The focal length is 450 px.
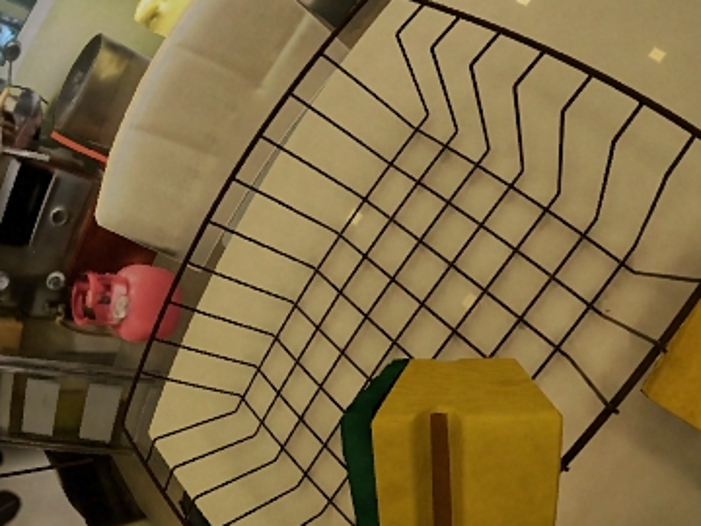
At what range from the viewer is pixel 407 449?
0.07 metres

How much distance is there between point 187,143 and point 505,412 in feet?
2.23

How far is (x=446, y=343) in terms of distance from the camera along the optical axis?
0.27m

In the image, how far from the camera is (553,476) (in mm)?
67

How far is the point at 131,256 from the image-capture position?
165.9cm

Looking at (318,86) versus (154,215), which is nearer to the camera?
(154,215)

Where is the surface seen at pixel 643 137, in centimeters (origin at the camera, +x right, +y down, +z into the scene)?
(17.4, -8.6, 22.9)

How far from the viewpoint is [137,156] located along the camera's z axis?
61.4 centimetres

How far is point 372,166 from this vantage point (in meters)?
0.33

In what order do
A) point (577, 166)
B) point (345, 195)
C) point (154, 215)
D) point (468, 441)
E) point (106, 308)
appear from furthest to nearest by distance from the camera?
1. point (106, 308)
2. point (154, 215)
3. point (345, 195)
4. point (577, 166)
5. point (468, 441)

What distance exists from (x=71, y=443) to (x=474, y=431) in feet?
6.43

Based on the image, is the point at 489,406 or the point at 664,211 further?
the point at 664,211

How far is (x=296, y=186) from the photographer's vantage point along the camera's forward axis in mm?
368

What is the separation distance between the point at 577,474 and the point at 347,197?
24.8 cm

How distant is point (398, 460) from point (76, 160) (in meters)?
1.71

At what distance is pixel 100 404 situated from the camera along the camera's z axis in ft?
4.94

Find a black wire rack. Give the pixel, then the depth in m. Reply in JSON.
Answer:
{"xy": [600, 417], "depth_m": 0.148}

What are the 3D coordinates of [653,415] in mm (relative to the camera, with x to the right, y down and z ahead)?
(166, 82, 197)
